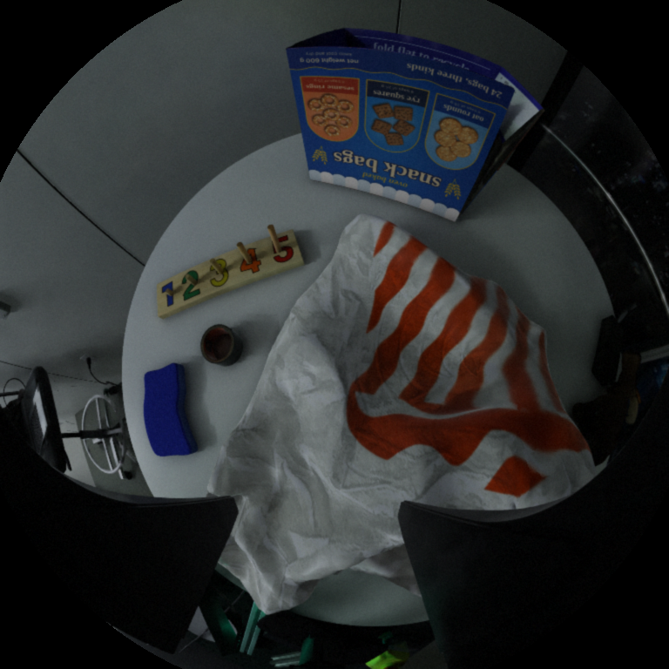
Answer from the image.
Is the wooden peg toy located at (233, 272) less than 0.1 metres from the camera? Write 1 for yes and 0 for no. 0
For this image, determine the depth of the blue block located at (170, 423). Approximately 0.251 metres
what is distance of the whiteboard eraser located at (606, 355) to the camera Approximately 0.243 metres
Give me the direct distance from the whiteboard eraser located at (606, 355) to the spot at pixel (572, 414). Approximately 0.124 metres
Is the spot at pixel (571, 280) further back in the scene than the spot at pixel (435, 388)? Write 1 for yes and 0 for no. 1
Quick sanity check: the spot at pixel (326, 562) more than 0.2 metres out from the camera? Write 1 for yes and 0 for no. 0
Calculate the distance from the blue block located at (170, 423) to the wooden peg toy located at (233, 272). Approximately 0.209 metres
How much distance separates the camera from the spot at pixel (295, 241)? Approximately 0.312 metres
